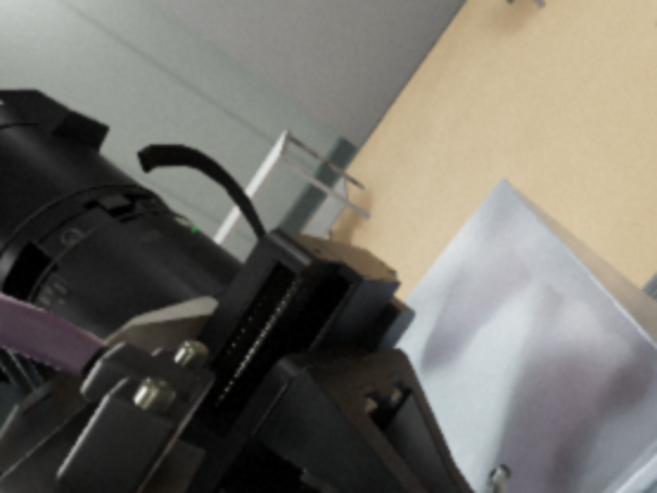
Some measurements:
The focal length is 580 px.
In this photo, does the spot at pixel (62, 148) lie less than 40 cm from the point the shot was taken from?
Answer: Yep.
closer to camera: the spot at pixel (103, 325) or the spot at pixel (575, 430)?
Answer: The spot at pixel (103, 325).
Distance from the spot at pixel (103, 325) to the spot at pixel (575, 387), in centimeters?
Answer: 21.4 cm.
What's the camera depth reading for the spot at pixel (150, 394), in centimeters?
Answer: 9.3 cm.
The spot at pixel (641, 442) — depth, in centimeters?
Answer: 21.5 cm.
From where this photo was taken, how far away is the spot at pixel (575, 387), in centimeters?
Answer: 27.3 cm.
